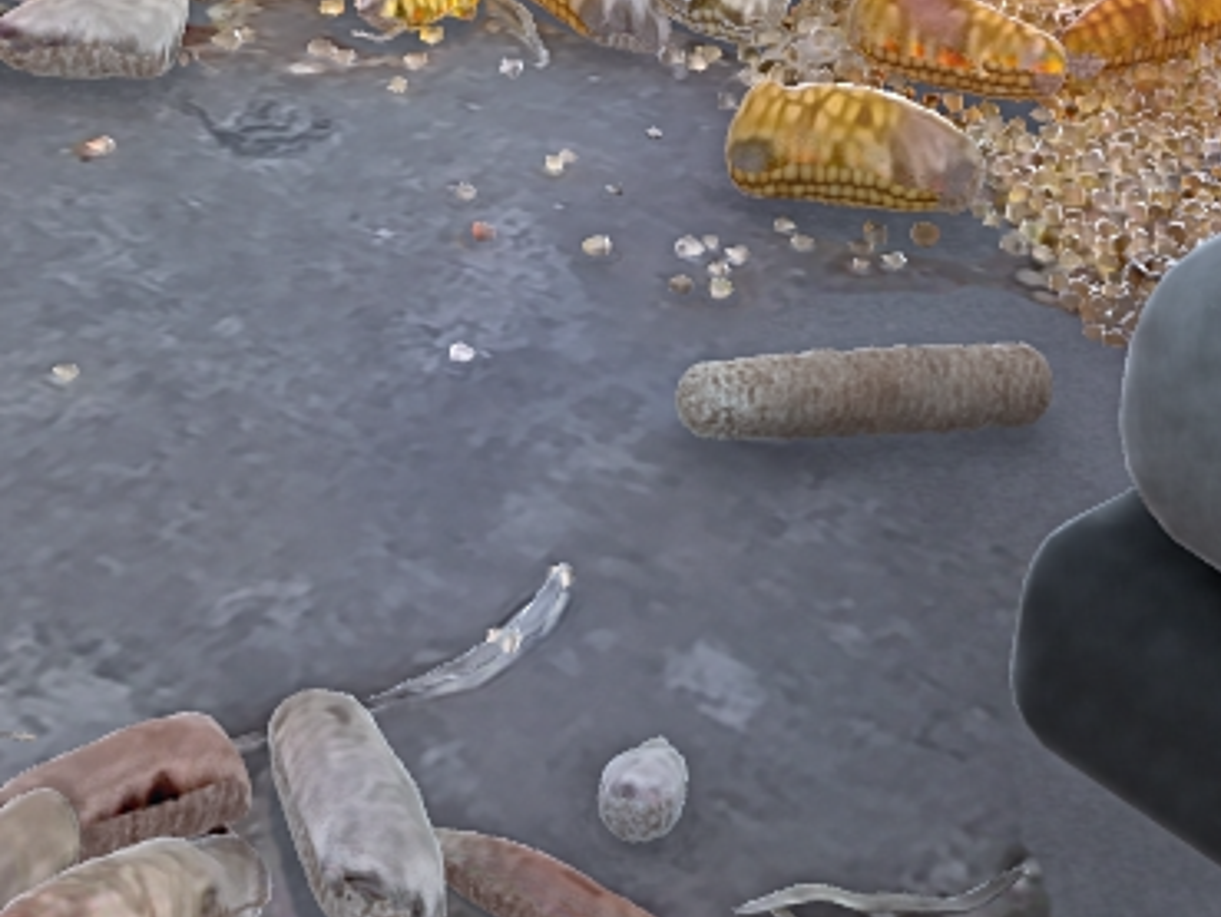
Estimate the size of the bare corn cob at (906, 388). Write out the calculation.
Physical span ≈ 11.2 cm
Endpoints: (675, 400), (1051, 382)
Apparent span = sqrt((1051 - 675)^2 + (400 - 382)^2) = 376 px
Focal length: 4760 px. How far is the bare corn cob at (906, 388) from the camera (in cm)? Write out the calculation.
Depth = focal length * physical span / apparent span = 4760 * 11.2 / 376 = 141.8 cm
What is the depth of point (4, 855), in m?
1.110
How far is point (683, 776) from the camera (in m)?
1.218
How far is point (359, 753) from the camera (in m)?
1.183
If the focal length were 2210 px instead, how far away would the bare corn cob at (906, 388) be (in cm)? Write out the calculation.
Depth = focal length * physical span / apparent span = 2210 * 11.2 / 376 = 65.8 cm
